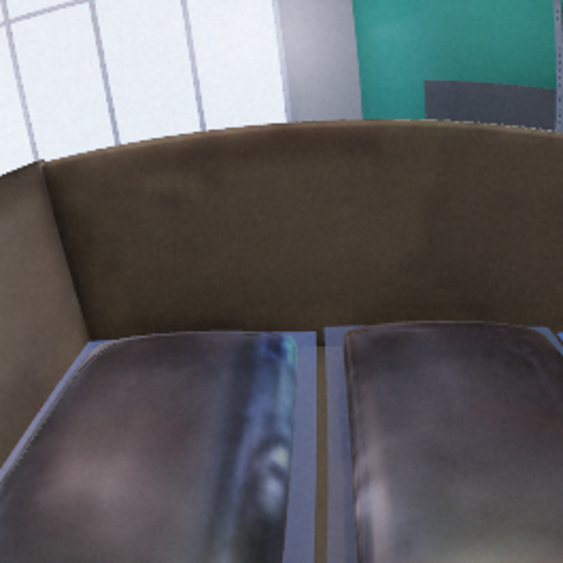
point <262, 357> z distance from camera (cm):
15.1
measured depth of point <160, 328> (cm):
19.6
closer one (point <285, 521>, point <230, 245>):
point <285, 521>
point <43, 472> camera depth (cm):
10.3
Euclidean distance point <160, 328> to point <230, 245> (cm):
4.8
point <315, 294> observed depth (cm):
18.6
